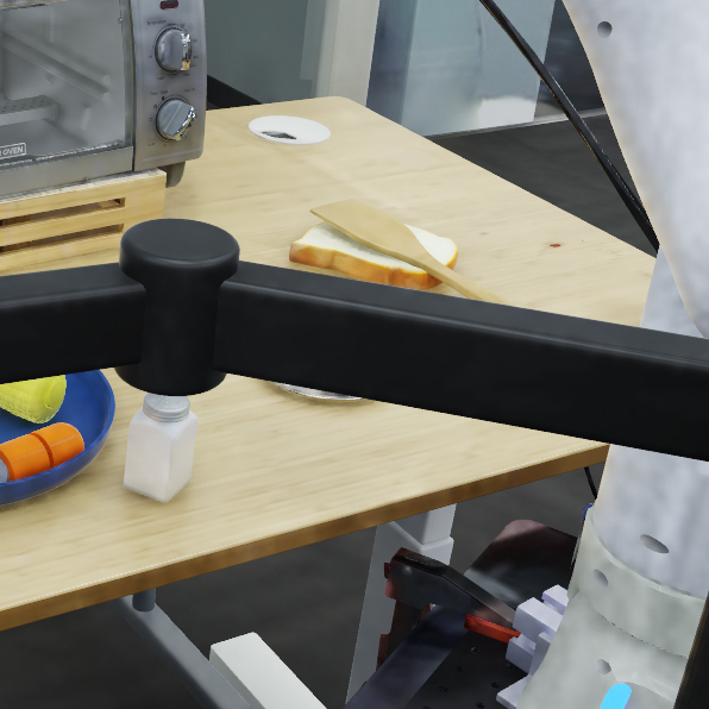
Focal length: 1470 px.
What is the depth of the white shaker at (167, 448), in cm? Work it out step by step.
Actual size ≈ 4.6 cm
Edges: (127, 443), (193, 452)
Apparent size = √((193 - 127)² + (452 - 443)²) = 67 px
Depth = focal length × actual size / apparent size = 1470 × 4.6 / 67 = 100.9 cm
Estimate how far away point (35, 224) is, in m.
1.27
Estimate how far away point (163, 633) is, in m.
2.02
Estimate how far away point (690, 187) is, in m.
0.60
